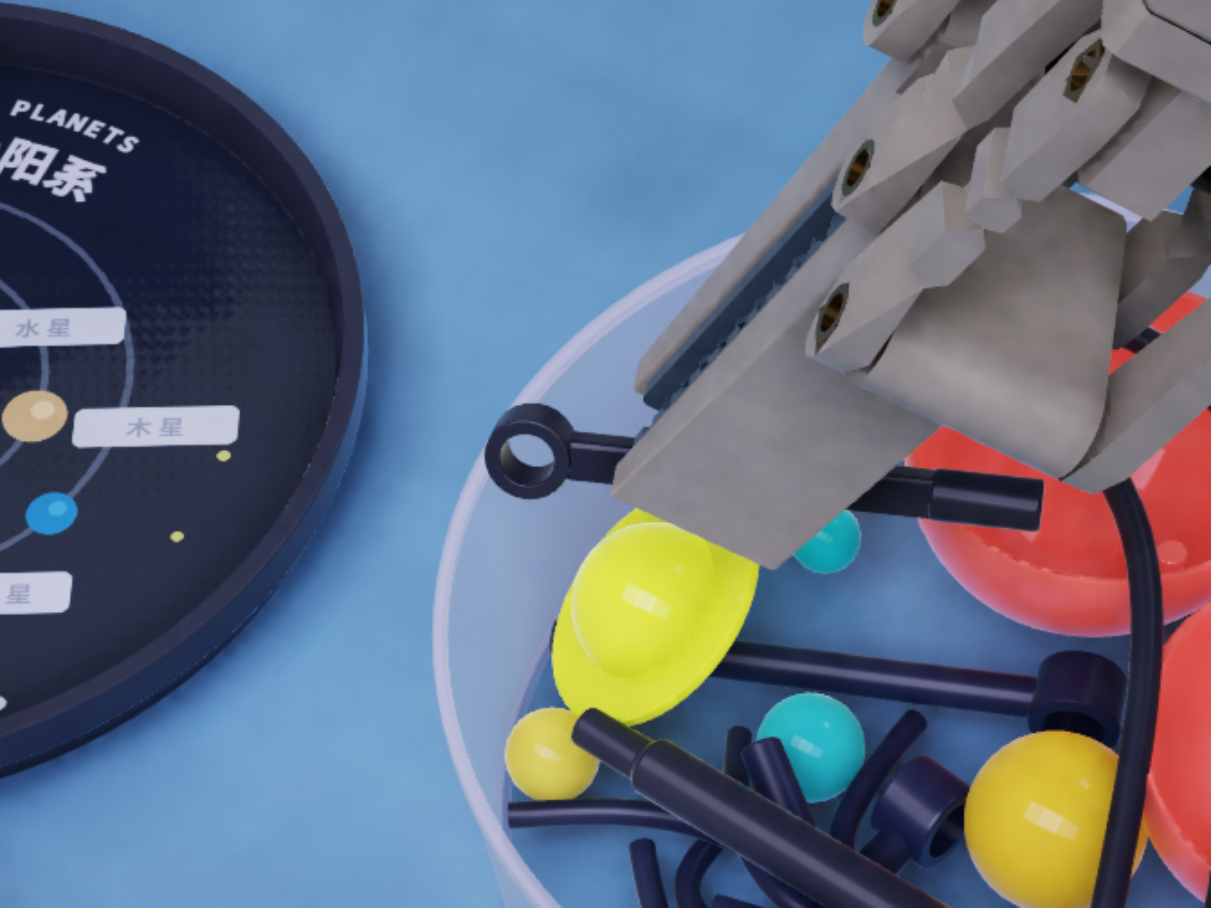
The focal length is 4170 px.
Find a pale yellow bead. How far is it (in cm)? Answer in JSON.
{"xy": [557, 771], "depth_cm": 48.3}
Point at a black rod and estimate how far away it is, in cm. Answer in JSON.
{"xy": [1008, 501], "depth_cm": 44.6}
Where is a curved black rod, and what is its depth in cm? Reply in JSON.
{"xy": [892, 752], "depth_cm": 48.6}
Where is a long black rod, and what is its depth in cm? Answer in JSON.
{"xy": [1076, 701], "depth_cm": 48.2}
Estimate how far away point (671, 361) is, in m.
0.448
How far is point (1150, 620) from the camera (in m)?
0.469
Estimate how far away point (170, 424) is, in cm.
52.9
